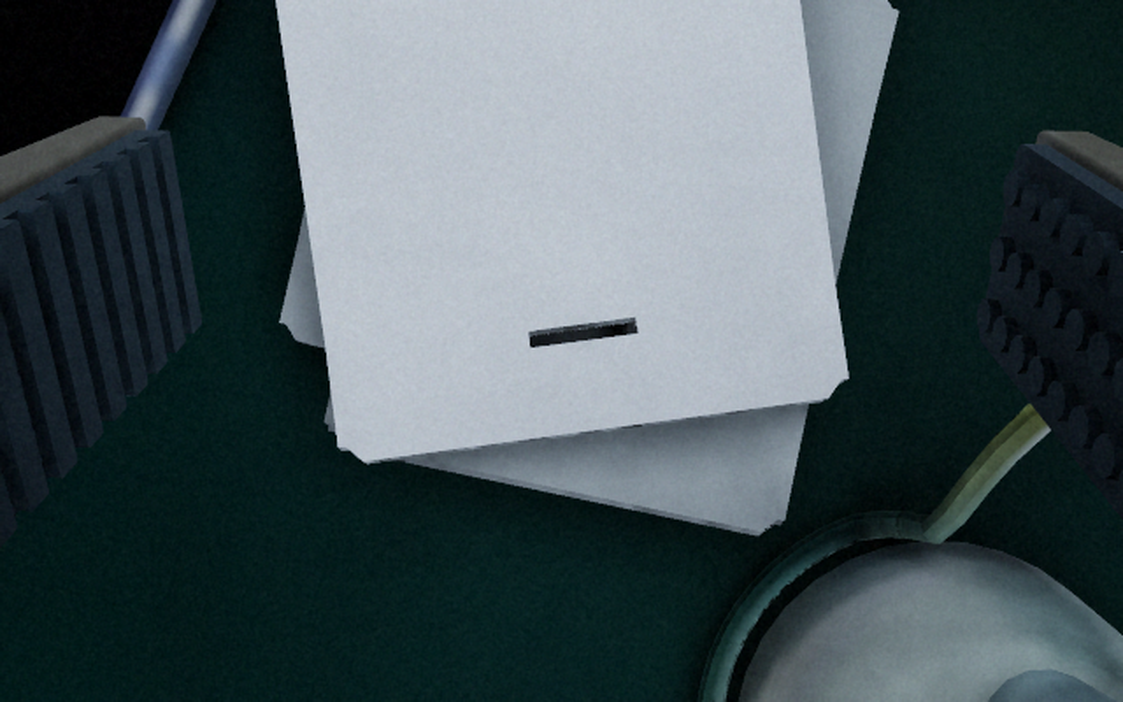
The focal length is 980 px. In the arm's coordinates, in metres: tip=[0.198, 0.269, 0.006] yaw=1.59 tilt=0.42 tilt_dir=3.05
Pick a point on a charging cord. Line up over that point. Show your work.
Charging cord: at (985, 476)
Where the gripper would land: (577, 221)
Offset right in the image ≈ 0.056 m
Offset up in the image ≈ -0.033 m
Image right, in the arm's axes = (cos(yaw), sin(yaw)) = (cos(1.59), sin(1.59)) = (-0.019, 1.000)
Image up, in the arm's axes = (-sin(yaw), cos(yaw)) = (-1.000, -0.019)
Move = offset right · image right + offset up · image up = 0.056 · (-0.019, 1.000) + (-0.033) · (-1.000, -0.019) = (0.032, 0.057) m
Goal = tip + move = (0.198, 0.269) + (0.032, 0.057) = (0.230, 0.326) m
Distance to move = √(0.032² + 0.057²) = 0.065 m
Lined up before the move (within 0.02 m)? 0.065 ≥ 0.02, so no
